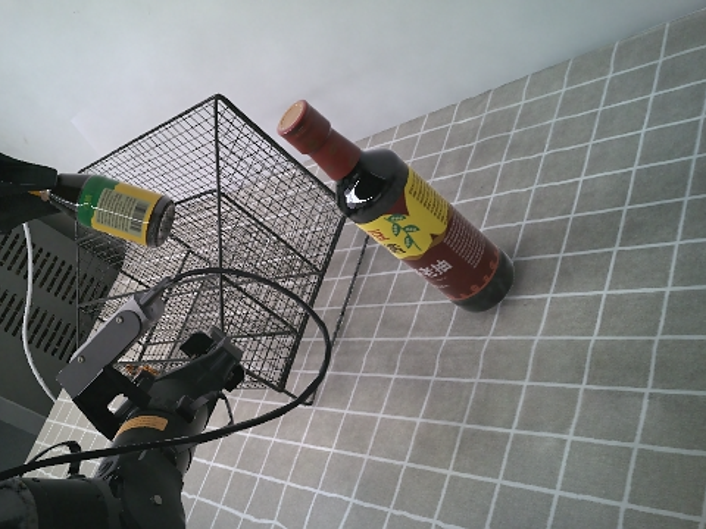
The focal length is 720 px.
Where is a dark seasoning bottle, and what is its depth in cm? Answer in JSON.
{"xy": [450, 250], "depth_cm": 57.6}
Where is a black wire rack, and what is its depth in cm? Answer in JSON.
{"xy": [228, 106], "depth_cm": 71.9}
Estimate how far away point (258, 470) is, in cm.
74.2
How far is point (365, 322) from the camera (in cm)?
74.3
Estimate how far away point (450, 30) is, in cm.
74.5
